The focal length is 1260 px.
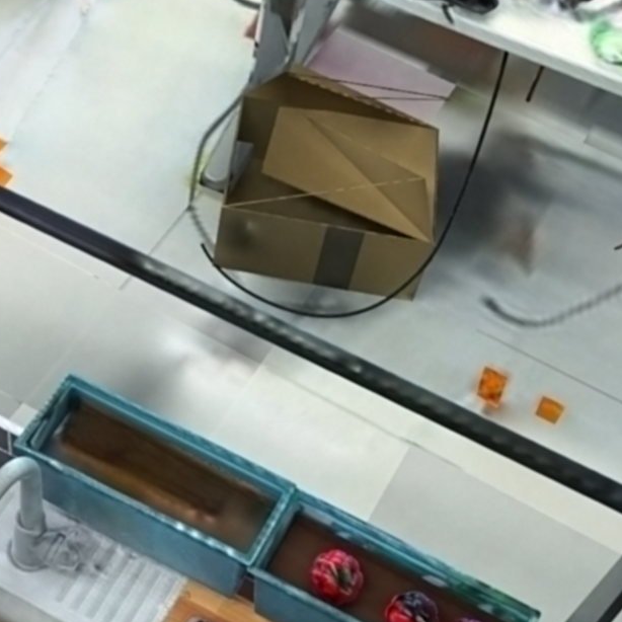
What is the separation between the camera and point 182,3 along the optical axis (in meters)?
2.809

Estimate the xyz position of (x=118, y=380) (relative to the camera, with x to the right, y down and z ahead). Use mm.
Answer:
(-336, 121, 2166)

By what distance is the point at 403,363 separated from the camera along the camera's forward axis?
2291 mm

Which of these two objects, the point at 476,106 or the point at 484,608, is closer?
the point at 484,608

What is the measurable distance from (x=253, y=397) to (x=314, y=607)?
104.0cm

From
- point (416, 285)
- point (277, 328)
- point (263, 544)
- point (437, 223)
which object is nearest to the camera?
point (277, 328)

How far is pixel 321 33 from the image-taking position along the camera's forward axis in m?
2.819

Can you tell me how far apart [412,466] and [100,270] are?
67.4cm

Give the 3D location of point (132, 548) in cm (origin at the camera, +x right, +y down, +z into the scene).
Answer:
(-19.3, 25.7, 134.5)

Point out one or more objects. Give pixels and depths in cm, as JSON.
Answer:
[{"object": "teal planter box", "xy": [99, 469], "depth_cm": 125.0}, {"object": "red toy fruit", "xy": [331, 575], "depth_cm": 118.2}]

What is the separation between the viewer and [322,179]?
2.330 m

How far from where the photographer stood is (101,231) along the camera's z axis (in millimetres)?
2366

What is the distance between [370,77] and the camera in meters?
2.755

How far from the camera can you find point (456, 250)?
2.482 metres

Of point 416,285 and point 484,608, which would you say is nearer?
point 484,608

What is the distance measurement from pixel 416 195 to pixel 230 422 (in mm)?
506

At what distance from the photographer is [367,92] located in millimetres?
2723

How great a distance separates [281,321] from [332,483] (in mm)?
1218
